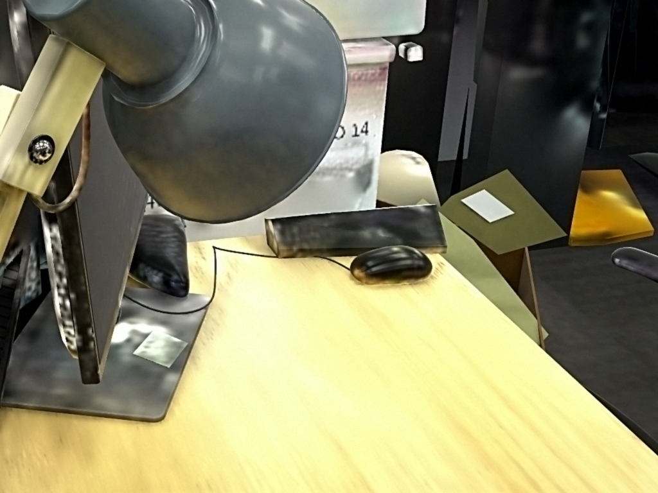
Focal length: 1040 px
[request] Ranking the surface at [60, 308] and the black computer mouse at pixel [403, 270] by distance from the camera, which comes out farther?
[reply] The black computer mouse at pixel [403, 270] is more distant.
[request] Ranking the surface at [507, 271] and the surface at [10, 284] by distance from the camera, which comes out farther?
[reply] The surface at [507, 271] is more distant.
[request] Ranking the surface at [268, 450] and the surface at [452, 227] by distance from the camera, which comes out farther?
[reply] The surface at [452, 227] is more distant.
[request] Give me the range from the camera to the surface at [121, 159]. Report lengths in metres.
[reply] The depth is 1.051 m.
[request] Could you estimate how far the surface at [8, 371] is from the camera, in metres?
[reply] The surface at [8, 371] sits about 1.068 m away.
